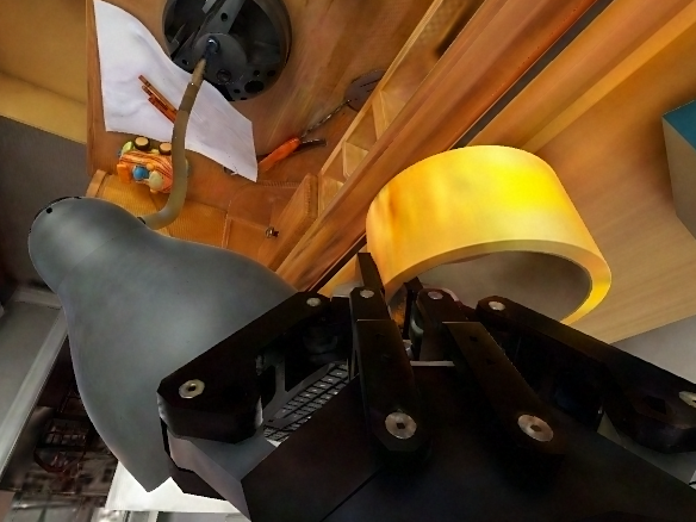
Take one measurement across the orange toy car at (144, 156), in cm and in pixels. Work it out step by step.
Physical span ≈ 8.6 cm
Endpoints: (144, 137), (144, 183)
Apparent span = 183 - 137 = 46 px
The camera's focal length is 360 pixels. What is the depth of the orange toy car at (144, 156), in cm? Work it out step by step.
Distance = focal length * physical span / apparent span = 360 * 8.6 / 46 = 67.3 cm
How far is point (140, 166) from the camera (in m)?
0.66
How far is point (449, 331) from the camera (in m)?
0.10
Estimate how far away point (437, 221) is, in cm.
13.0
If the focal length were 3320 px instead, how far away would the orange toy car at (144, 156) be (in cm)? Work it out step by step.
Distance = focal length * physical span / apparent span = 3320 * 8.6 / 46 = 620.7 cm
